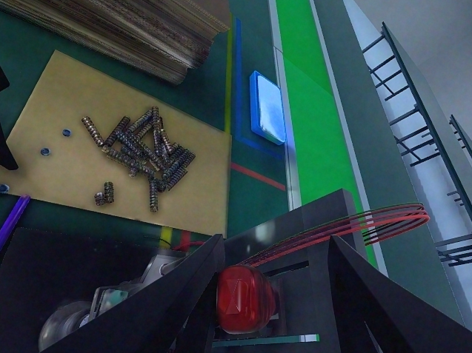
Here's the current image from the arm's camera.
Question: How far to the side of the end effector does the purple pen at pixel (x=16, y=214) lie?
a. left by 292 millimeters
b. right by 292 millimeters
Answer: a

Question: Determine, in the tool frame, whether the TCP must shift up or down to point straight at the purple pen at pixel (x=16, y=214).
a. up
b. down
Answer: b

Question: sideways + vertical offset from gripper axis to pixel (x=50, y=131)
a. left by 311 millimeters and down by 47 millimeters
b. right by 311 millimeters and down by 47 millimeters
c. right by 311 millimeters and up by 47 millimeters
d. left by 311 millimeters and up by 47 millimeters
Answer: a

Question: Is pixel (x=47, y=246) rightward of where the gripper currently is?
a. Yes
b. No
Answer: b

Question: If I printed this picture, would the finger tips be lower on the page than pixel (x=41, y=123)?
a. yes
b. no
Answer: a

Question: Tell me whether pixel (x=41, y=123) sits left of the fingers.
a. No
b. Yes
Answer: b

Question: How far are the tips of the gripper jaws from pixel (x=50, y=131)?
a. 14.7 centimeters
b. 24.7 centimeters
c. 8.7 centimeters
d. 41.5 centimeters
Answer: d

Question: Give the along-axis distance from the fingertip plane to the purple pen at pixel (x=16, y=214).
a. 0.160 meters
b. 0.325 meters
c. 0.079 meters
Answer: a

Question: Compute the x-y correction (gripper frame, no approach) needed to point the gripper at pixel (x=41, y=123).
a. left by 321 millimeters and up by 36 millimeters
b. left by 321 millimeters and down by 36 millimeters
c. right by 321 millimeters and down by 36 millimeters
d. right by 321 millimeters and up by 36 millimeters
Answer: b

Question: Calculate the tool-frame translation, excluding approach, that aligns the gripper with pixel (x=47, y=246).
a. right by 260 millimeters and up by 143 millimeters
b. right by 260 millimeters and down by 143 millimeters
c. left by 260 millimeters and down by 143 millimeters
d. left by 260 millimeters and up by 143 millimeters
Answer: c

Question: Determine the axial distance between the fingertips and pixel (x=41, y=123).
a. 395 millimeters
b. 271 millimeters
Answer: b

